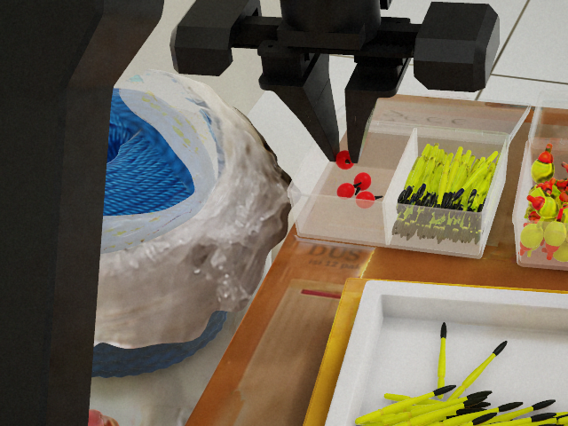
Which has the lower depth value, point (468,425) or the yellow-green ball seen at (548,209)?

Point (468,425).

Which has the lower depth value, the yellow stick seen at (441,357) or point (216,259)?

The yellow stick seen at (441,357).

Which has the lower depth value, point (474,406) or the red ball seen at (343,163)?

Point (474,406).

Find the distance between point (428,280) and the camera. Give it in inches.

30.5 inches.

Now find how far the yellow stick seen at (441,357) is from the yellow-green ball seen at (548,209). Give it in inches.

5.6 inches.

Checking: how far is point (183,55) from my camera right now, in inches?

28.7 inches.

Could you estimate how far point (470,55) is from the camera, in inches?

26.7 inches.

